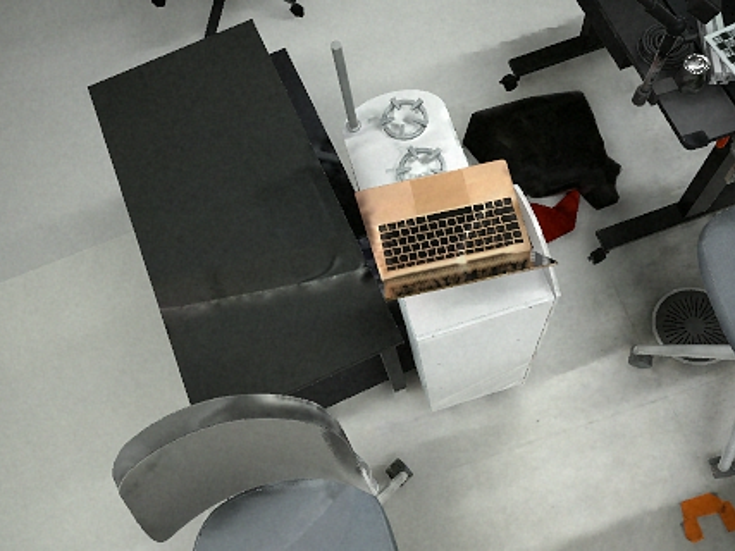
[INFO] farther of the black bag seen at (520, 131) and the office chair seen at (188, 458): The black bag.
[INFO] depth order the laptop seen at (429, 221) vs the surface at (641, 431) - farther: The surface at (641, 431).
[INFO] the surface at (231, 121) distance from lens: 6.2 feet.
